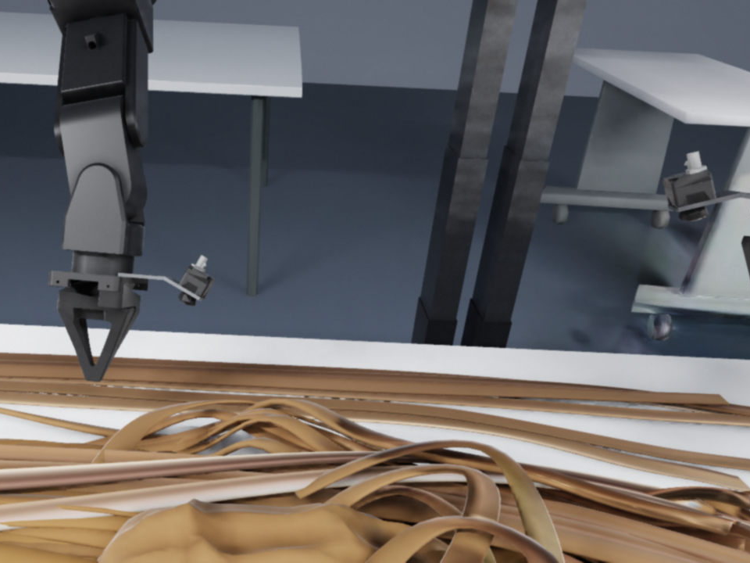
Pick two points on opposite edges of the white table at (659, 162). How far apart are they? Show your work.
Real size: about 76.8 cm
Edges: (657, 228), (665, 52)
Size in the image = sqrt((665 - 657)^2 + (228 - 52)^2) = 176 px
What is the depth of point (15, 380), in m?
0.711
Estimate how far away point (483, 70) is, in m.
0.951
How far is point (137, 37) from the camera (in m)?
0.674
